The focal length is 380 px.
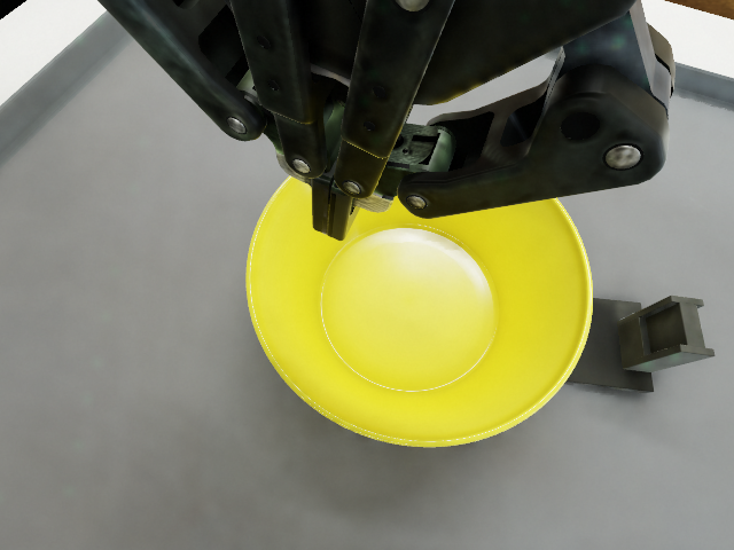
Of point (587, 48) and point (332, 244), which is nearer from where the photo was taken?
point (587, 48)

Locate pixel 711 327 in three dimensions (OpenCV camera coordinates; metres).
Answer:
(0.232, 0.035, 0.250)

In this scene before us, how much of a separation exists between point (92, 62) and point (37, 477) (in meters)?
0.326

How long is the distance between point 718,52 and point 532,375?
41.7cm

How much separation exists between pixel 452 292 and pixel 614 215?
14.6 cm

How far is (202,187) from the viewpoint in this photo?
0.970 feet

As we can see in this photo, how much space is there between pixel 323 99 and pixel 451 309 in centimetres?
18.6

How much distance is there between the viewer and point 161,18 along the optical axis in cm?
8.3

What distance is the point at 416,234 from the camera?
0.274 m

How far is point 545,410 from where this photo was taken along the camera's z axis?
229 millimetres

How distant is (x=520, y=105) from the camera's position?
88 mm

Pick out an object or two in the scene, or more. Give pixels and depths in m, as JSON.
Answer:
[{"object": "small black stand", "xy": [649, 347], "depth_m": 0.216}]

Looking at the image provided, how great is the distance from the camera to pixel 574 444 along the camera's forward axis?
0.221m

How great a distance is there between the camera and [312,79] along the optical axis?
83 millimetres

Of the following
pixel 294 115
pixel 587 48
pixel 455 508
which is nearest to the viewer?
pixel 587 48

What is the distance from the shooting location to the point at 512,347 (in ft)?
0.728

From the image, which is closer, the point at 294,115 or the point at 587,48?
the point at 587,48

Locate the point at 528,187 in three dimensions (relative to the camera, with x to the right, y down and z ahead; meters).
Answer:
(0.035, -0.019, 0.082)
